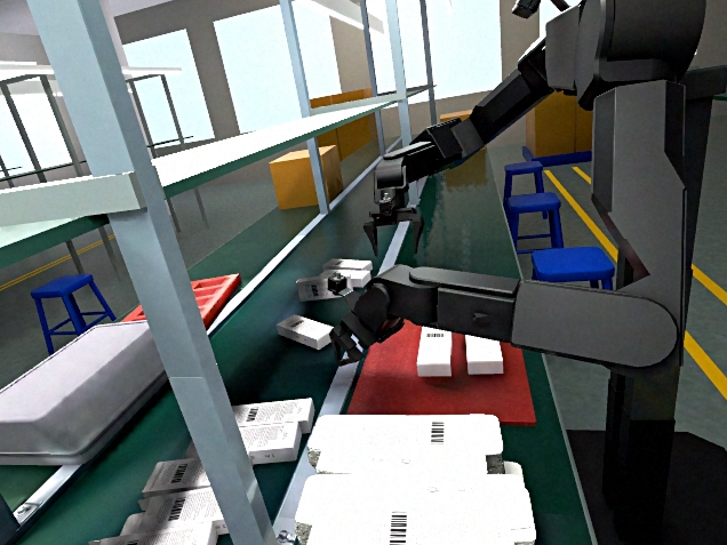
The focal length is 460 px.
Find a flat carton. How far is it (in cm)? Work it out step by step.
Pixel: (381, 528)
Opposite edges: (296, 519), (532, 519)
Size in the image = 532 - 296 = 236 px
Actual size ≈ 22.4 cm
Distance from the camera = focal length × actual size / size in the image = 460 × 22.4 / 236 = 43.7 cm
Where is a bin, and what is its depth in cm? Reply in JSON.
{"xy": [28, 414], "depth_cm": 78.6}
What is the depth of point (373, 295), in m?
0.687
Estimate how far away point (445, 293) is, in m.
0.618
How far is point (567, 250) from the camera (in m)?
2.104
